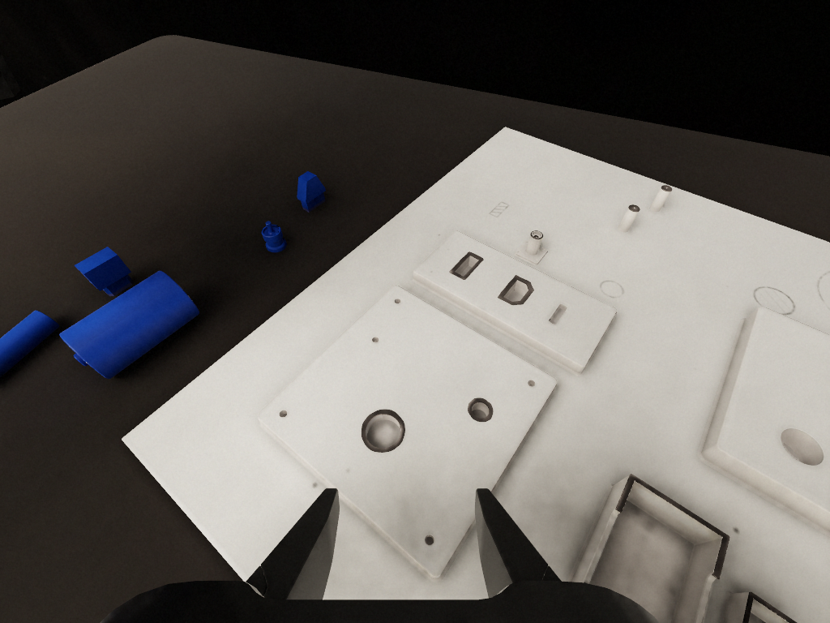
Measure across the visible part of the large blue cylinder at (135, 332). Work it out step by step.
Actual size ≈ 3.3 cm
Endpoints: (113, 300), (149, 351)
Apparent size = √((149 − 113)² + (351 − 300)²) = 62 px
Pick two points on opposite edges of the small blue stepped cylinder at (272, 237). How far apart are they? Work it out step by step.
Actual size ≈ 2.3 cm
Endpoints: (266, 222), (279, 252)
Apparent size = √((279 − 266)² + (252 − 222)²) = 33 px
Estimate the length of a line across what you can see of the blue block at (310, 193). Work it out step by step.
Actual size ≈ 2.8 cm
Endpoints: (299, 176), (318, 205)
Apparent size = √((318 − 299)² + (205 − 176)²) = 35 px
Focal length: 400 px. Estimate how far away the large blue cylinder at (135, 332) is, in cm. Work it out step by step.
Depth = focal length × actual size ÷ apparent size = 400 × 3.3 ÷ 62 = 21.3 cm
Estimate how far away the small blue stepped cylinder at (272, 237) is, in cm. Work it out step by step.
Depth = focal length × actual size ÷ apparent size = 400 × 2.3 ÷ 33 = 27.9 cm
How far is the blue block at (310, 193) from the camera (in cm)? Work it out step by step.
Depth = focal length × actual size ÷ apparent size = 400 × 2.8 ÷ 35 = 32.0 cm
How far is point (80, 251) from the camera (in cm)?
28.9
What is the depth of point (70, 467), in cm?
19.6
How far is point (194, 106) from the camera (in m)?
0.421
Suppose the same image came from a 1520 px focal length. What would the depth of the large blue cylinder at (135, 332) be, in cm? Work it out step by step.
Depth = focal length × actual size ÷ apparent size = 1520 × 3.3 ÷ 62 = 80.9 cm
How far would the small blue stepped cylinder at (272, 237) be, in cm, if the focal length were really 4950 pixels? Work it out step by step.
Depth = focal length × actual size ÷ apparent size = 4950 × 2.3 ÷ 33 = 345.0 cm
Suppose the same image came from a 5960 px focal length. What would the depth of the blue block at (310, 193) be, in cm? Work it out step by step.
Depth = focal length × actual size ÷ apparent size = 5960 × 2.8 ÷ 35 = 476.8 cm
